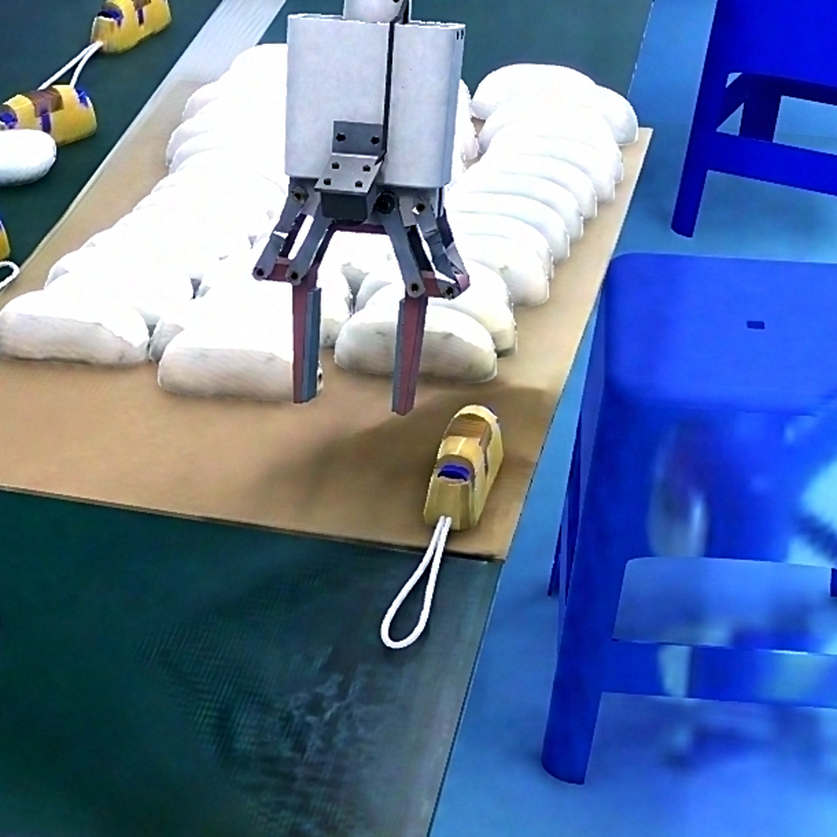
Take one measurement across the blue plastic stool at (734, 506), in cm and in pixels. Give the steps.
Real span ≈ 43.5 cm
Edges: (724, 701), (747, 258)
Span in pixels = √((747 - 724)² + (701 - 258)²) = 444 px
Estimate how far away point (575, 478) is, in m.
2.51
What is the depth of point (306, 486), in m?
1.32
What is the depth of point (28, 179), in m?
1.70
